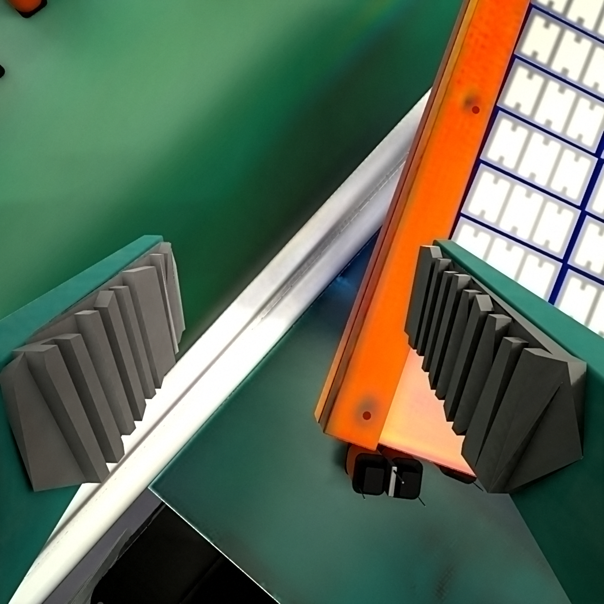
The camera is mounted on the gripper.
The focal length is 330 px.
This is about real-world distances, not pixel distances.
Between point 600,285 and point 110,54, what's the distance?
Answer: approximately 377 mm
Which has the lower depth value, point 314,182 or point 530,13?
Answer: point 530,13
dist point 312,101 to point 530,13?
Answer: approximately 194 mm
